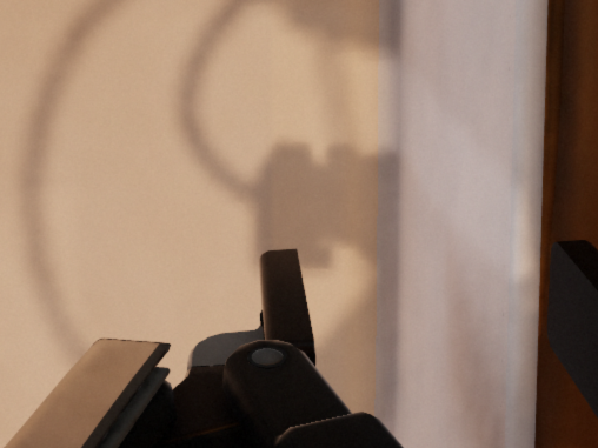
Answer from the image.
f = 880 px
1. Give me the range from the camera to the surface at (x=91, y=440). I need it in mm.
100 mm
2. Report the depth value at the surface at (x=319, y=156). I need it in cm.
28 cm
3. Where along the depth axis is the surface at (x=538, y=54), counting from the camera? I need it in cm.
12 cm
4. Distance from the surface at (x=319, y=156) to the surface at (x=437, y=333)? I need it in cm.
10 cm
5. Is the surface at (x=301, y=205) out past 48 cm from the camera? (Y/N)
N
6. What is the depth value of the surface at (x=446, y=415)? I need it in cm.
19 cm
